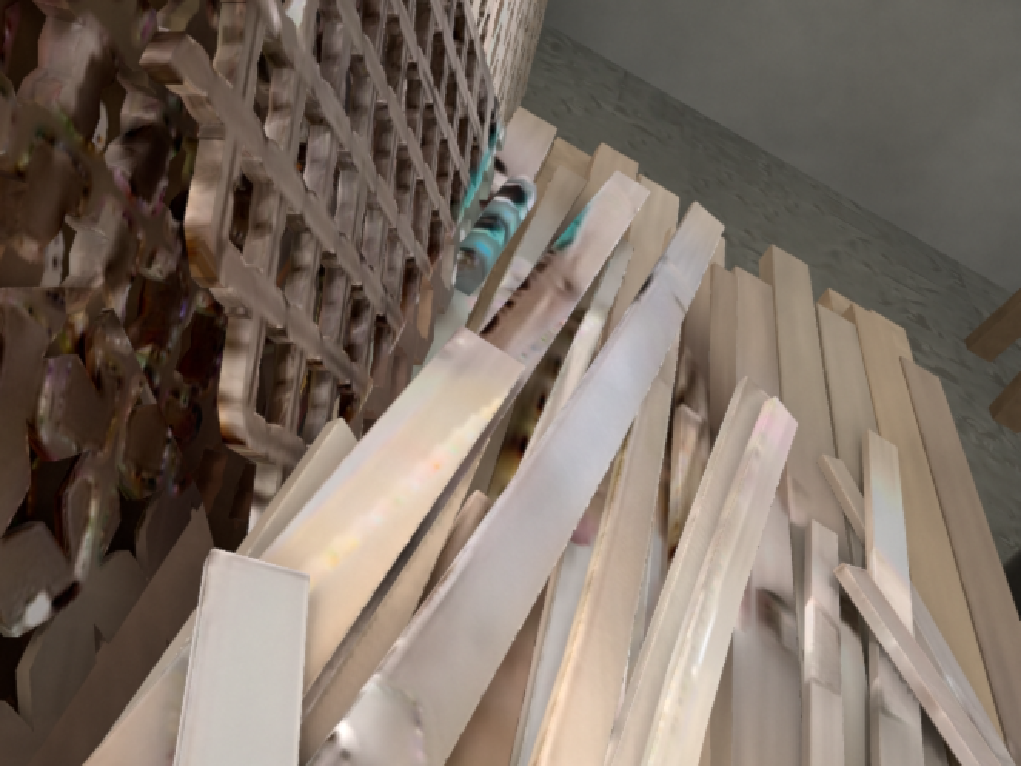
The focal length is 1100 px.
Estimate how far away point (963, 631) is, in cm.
67.8
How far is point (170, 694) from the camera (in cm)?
29.2
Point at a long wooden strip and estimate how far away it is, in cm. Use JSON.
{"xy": [459, 407], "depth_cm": 46.1}
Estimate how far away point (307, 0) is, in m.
0.385
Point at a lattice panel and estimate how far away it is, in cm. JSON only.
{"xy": [459, 159], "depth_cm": 68.2}
